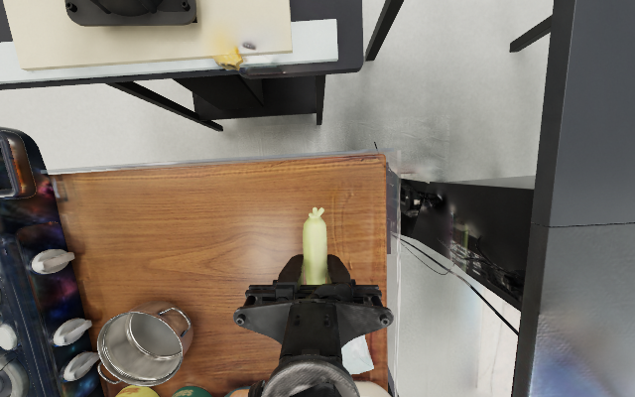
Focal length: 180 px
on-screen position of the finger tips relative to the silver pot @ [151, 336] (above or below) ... Above.
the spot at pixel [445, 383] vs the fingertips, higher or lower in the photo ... Lower.
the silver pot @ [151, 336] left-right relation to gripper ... Left.
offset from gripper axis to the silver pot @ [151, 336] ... 0.222 m to the left; 0.128 m down.
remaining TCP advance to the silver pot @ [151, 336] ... 0.048 m.
